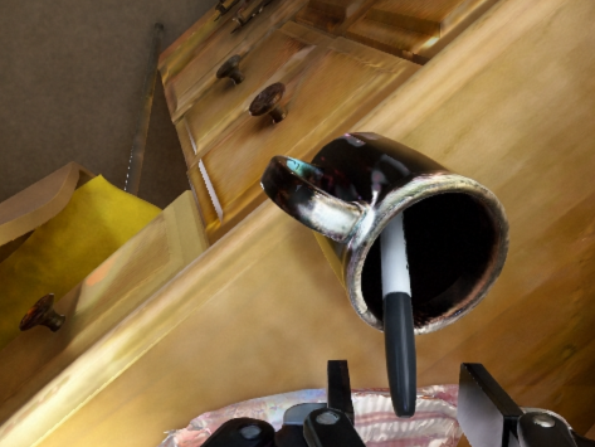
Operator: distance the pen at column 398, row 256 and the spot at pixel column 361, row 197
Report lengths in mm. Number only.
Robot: 33
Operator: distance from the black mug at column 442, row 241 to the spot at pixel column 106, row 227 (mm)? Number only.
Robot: 373
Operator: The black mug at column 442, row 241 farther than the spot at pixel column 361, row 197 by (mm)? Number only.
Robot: 44
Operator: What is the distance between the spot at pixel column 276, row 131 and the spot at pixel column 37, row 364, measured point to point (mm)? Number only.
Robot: 231
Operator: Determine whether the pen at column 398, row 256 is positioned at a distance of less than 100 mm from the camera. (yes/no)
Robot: No.
